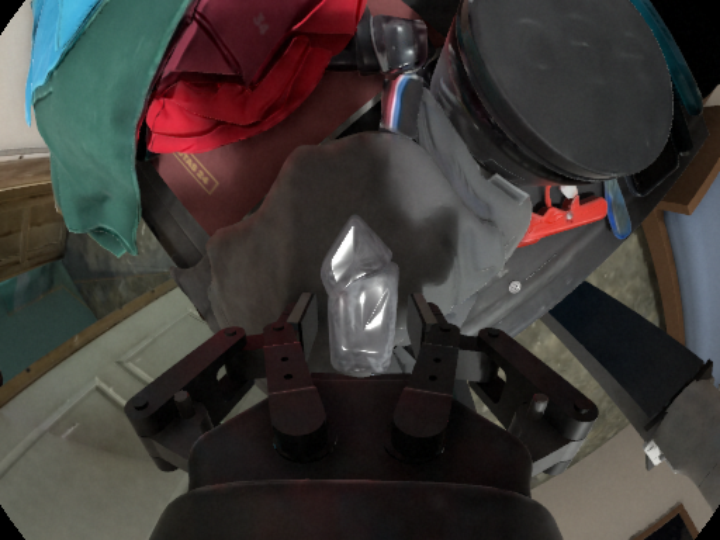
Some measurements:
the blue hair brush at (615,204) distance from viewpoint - 18.3 cm
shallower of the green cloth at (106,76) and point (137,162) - the green cloth at (106,76)
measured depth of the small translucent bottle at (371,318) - 14.9 cm
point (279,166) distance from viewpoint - 19.3 cm
